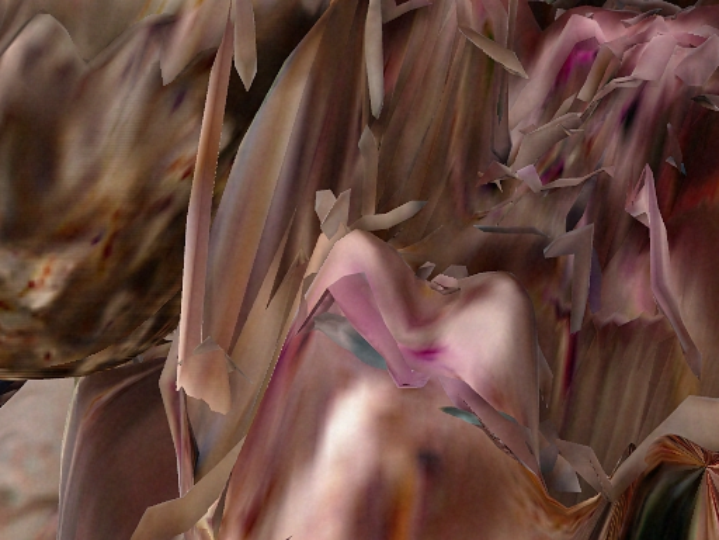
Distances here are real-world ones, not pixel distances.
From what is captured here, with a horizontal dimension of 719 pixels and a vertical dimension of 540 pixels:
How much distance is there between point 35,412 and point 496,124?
185 millimetres

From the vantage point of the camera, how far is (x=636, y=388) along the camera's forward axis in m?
0.366

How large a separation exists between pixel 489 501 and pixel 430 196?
9.6 cm

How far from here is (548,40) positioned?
1.383 ft

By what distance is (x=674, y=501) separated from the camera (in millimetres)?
325

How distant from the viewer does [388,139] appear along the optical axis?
1.340 ft

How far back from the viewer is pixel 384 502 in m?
0.332

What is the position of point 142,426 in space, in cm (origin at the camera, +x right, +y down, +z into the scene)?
(-5.1, 3.7, 45.3)

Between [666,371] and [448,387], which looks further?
[666,371]

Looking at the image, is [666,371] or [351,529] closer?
[351,529]

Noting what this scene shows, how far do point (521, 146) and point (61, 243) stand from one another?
0.099m

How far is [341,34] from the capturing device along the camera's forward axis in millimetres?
397

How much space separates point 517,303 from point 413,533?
0.044m

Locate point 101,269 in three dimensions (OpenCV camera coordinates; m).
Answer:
(-0.055, 0.000, 0.414)

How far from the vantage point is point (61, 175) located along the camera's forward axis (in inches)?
15.44

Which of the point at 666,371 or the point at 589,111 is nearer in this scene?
the point at 666,371

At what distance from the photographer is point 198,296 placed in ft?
1.249

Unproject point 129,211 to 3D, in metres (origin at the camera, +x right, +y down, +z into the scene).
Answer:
(-0.049, -0.012, 0.406)

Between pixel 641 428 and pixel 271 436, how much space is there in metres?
0.072

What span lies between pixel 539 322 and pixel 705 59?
0.069 meters

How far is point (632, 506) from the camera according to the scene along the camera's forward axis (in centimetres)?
32.8

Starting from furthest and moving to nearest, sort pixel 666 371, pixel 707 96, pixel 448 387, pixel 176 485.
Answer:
pixel 176 485 → pixel 707 96 → pixel 666 371 → pixel 448 387

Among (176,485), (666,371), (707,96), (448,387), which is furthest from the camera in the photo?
(176,485)
